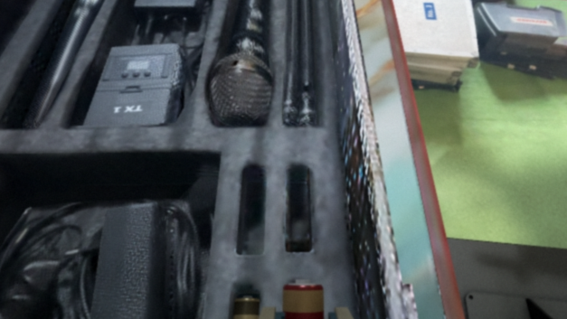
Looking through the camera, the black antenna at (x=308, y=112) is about 21.6 centimetres away.
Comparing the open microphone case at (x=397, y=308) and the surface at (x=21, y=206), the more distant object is the surface at (x=21, y=206).
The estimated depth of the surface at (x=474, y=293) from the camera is 62.7 centimetres.
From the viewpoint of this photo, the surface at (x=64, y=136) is 20.6 centimetres away.
